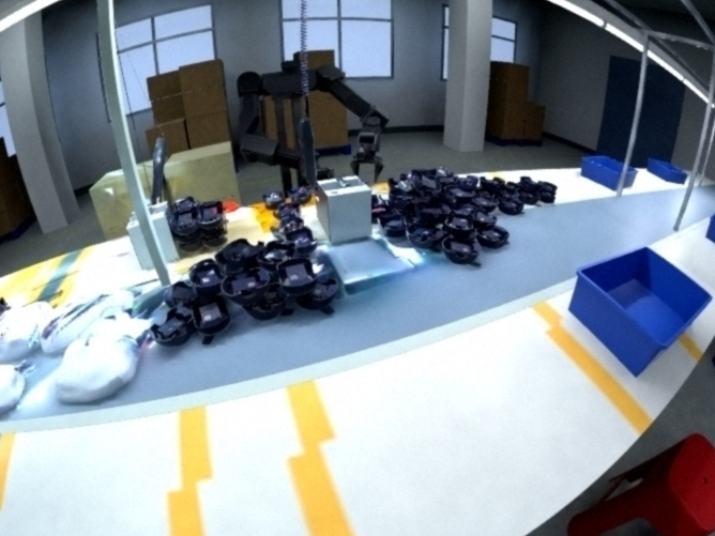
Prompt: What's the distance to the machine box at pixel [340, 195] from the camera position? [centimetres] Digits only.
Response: 84.9

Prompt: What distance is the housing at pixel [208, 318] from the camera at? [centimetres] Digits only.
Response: 62.8

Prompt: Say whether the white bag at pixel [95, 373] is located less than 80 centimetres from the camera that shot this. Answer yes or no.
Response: Yes

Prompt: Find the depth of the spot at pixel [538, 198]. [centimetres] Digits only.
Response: 112.9

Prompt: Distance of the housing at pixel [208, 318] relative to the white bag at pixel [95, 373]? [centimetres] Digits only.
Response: 26.9

